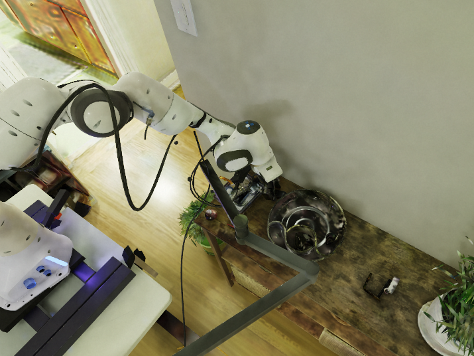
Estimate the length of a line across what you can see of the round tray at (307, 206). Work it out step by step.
Actual size ≈ 27.6 cm
Edge pixels: (273, 205), (343, 240)
Size in pixels = √((343 − 273)² + (240 − 205)²) = 78 px
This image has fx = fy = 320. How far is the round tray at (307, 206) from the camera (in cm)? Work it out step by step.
Distance from the camera = focal length × actual size ÷ size in pixels = 320 × 27.6 ÷ 78 = 113.2 cm
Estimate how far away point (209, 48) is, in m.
0.995
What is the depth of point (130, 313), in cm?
90.1
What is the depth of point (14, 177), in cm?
178.3
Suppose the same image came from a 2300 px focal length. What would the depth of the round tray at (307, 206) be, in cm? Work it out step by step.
Distance from the camera = focal length × actual size ÷ size in pixels = 2300 × 27.6 ÷ 78 = 813.8 cm
